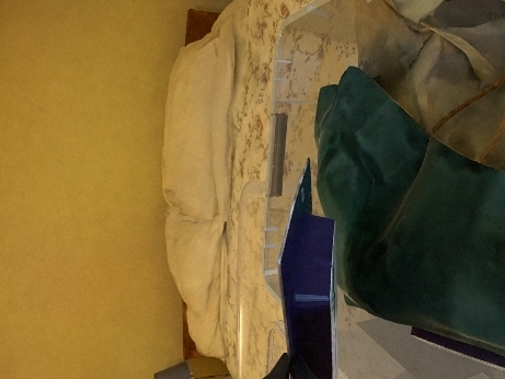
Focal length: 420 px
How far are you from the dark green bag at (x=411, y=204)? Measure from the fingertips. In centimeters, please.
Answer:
About 11.2 cm
